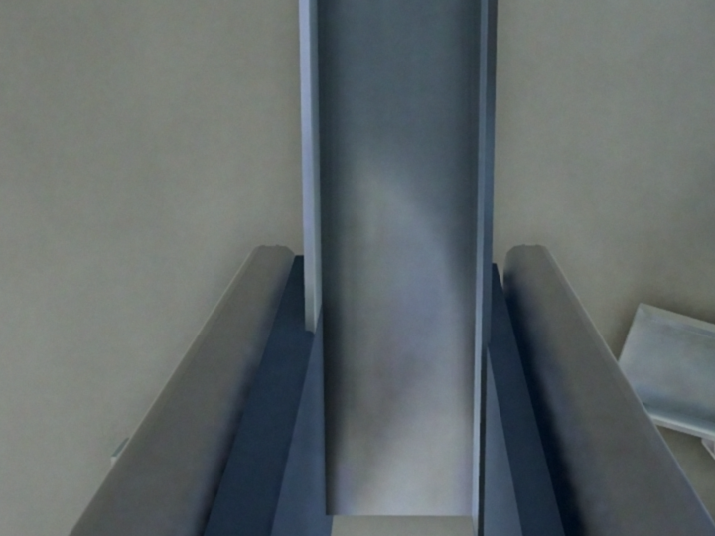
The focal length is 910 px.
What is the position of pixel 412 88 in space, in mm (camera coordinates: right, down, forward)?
(4, -13, 65)

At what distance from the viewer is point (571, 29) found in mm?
110

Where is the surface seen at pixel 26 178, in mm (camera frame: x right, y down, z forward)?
(-42, -11, 118)

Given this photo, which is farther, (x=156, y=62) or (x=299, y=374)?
(x=156, y=62)

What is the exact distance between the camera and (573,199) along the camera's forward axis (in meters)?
0.11

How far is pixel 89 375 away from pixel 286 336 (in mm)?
70

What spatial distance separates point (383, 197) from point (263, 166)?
0.172 feet

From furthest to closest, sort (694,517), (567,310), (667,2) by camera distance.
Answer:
(667,2)
(567,310)
(694,517)

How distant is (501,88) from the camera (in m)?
0.11

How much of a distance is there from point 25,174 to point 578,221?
7.0cm

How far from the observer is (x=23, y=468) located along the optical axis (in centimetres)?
12.7

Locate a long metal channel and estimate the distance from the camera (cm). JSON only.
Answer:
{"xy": [365, 213], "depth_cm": 6.6}

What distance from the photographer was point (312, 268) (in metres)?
0.06

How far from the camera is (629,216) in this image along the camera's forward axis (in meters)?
0.11

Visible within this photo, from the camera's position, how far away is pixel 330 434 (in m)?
0.07

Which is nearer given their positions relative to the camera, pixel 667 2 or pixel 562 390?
pixel 562 390

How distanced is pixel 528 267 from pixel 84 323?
0.233 feet

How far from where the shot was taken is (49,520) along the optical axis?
0.420 ft
